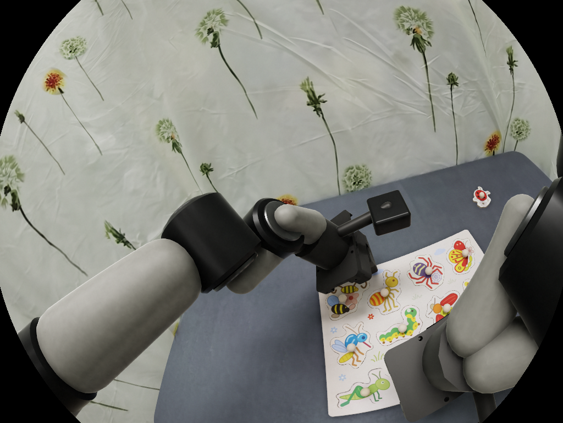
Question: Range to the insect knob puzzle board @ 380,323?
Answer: Looking through the camera, the insect knob puzzle board @ 380,323 is about 229mm away.

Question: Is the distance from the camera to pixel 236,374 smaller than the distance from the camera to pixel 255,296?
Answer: yes

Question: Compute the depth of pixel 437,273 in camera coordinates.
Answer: Measured from the camera, pixel 437,273 is 233mm away.

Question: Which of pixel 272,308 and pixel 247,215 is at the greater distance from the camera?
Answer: Between pixel 272,308 and pixel 247,215, the object deeper in the scene is pixel 272,308.

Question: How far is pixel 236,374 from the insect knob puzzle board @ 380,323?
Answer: The direct distance between pixel 236,374 and the insect knob puzzle board @ 380,323 works out to 242mm.

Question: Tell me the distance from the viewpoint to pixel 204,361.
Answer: By my estimate, pixel 204,361 is 284mm from the camera.

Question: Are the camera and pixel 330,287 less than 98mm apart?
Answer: no

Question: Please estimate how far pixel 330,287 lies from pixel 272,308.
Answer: The distance separating pixel 330,287 and pixel 272,308 is roughly 153mm.

